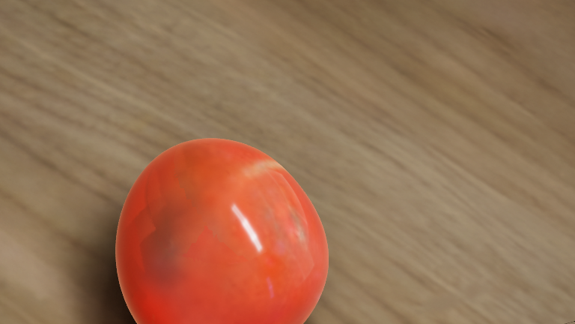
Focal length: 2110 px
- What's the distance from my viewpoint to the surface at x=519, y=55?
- 66.2 cm
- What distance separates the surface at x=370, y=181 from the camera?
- 62.9 cm
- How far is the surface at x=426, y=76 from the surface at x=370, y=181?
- 4.6 cm
